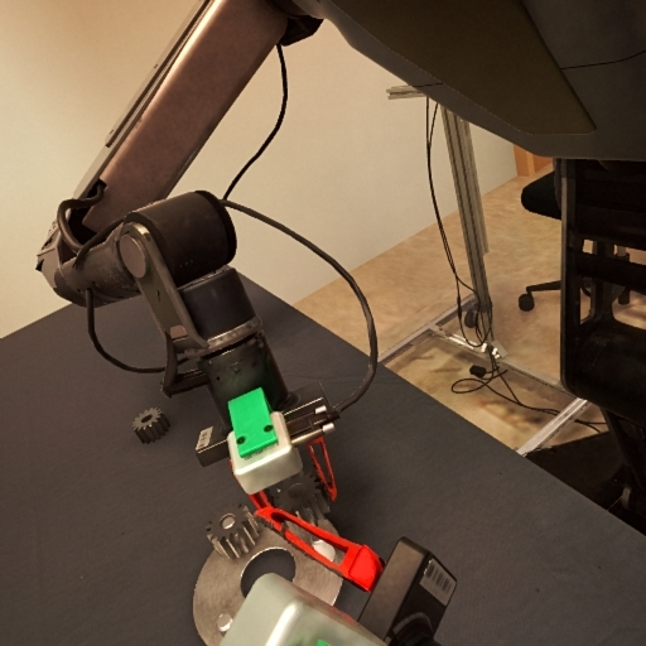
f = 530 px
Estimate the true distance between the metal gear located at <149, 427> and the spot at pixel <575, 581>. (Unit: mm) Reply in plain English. They're about 503 mm apart.
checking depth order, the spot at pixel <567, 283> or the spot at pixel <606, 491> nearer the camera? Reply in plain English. It's the spot at pixel <567, 283>.
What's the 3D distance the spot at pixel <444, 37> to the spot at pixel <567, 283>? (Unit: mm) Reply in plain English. Straight line: 406 mm.
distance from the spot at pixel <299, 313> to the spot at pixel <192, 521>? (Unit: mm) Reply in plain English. 389 mm or so.
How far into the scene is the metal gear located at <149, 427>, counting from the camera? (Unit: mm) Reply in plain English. Roughly 673 mm.
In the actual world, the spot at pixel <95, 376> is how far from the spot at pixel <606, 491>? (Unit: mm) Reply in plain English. It's about 999 mm.
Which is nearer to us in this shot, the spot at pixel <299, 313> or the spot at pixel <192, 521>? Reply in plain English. The spot at pixel <192, 521> is nearer the lens.
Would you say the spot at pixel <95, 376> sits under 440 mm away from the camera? no
